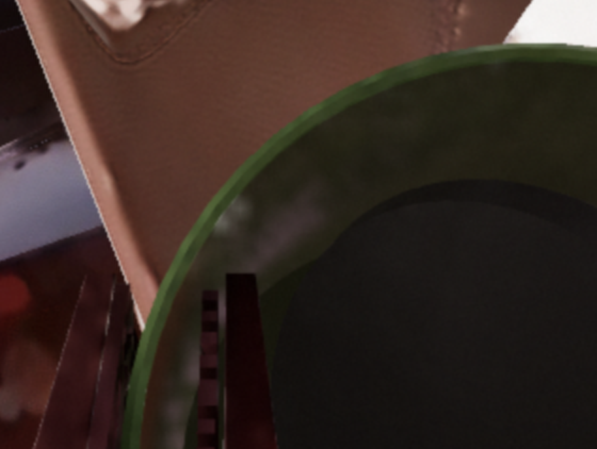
Question: nearer the camera? the point at (x=313, y=299) or the point at (x=513, y=49)
Answer: The point at (x=513, y=49).

Question: which one closer to camera, the point at (x=130, y=385) or the point at (x=541, y=40)?
Answer: The point at (x=130, y=385).

Question: Tell me if the point at (x=565, y=240) is beyond 30 centimeters from the camera.
Answer: No.

Question: Distance of the point at (x=445, y=210) from camera < 30 centimeters?
Answer: Yes.

